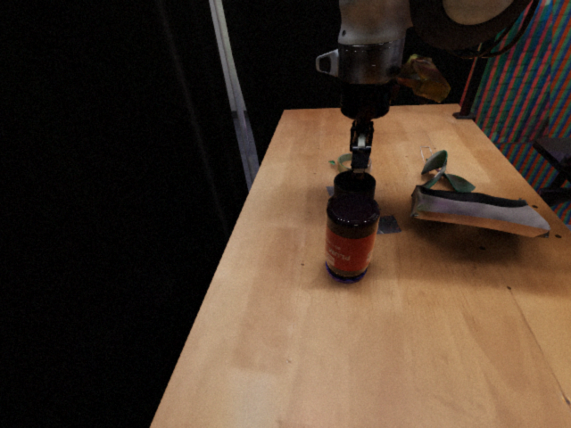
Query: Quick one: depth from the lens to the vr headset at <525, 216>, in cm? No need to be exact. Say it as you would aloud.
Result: forty-two centimetres
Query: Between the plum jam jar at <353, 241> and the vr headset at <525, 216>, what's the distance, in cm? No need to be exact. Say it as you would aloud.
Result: twenty-seven centimetres
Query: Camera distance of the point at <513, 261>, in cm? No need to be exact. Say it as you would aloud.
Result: forty-five centimetres
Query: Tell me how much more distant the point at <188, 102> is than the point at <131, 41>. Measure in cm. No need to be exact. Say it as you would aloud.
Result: twenty-five centimetres
